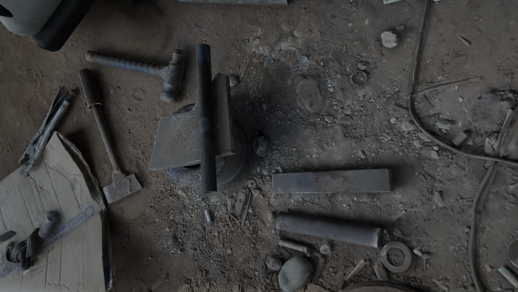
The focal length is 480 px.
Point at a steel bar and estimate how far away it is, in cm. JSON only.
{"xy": [307, 183], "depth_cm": 88.2}
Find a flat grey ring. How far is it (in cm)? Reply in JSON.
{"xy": [397, 252], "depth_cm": 81.2}
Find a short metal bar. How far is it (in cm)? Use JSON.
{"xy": [53, 218], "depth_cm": 113.5}
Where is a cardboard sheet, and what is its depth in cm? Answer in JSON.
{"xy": [80, 243], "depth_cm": 108.3}
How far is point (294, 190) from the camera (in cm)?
89.1
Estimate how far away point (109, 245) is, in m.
1.036
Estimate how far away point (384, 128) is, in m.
0.874
